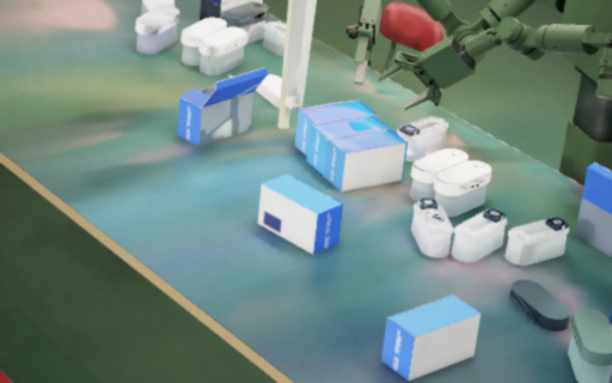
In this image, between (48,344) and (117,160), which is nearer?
(117,160)

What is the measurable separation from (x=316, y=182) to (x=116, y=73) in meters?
0.76

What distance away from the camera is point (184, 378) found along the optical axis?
448.0 cm

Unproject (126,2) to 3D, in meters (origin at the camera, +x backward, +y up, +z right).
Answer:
(-4.854, 0.553, -0.529)

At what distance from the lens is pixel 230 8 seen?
4649 millimetres

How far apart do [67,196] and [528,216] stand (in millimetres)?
1076

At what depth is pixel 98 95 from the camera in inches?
167.70

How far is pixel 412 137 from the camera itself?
405.8 centimetres

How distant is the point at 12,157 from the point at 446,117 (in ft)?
3.79

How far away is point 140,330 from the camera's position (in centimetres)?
467.2

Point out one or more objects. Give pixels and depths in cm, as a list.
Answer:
- translucent oblong housing (428, 238): 365.1 cm
- folding carton (297, 222): 362.9 cm
- box (218, 121): 406.1 cm
- white capped container (221, 61): 444.0 cm

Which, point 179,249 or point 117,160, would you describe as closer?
point 179,249

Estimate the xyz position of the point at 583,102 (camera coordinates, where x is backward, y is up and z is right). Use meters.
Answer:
(-4.064, 0.219, 0.684)

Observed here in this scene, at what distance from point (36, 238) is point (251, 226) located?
5.066 feet

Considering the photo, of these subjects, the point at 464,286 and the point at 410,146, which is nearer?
the point at 464,286

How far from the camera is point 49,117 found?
411.1 centimetres

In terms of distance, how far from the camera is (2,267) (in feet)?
16.11

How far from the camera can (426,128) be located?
4109 millimetres
